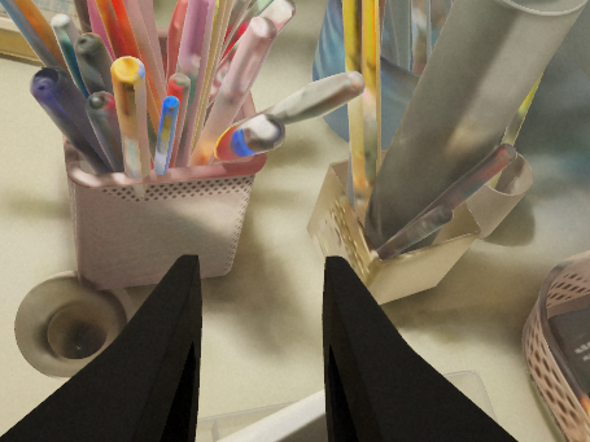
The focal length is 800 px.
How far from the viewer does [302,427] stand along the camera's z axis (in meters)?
0.32

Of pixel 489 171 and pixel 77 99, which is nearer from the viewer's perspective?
pixel 77 99

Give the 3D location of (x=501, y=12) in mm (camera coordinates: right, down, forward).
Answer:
(64, -65, 249)

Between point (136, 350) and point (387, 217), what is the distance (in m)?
0.27

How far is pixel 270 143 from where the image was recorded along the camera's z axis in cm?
27.5

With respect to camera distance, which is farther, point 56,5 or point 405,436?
point 56,5

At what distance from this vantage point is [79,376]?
92 millimetres

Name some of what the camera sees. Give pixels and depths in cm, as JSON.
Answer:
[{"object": "pen cup", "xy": [377, 266], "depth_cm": 35.8}]

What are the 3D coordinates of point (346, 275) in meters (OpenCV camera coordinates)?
(0.008, 0.008, 0.123)

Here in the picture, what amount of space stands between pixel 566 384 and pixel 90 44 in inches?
10.17

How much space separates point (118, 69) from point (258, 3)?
0.10 meters

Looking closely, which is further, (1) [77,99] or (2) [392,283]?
(2) [392,283]

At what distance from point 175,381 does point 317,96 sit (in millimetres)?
165

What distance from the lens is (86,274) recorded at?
1.205 feet

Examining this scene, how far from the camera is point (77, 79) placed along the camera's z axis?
29.5 centimetres

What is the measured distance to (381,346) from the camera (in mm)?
100

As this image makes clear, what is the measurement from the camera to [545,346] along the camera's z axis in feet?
1.24

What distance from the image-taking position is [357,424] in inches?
3.84
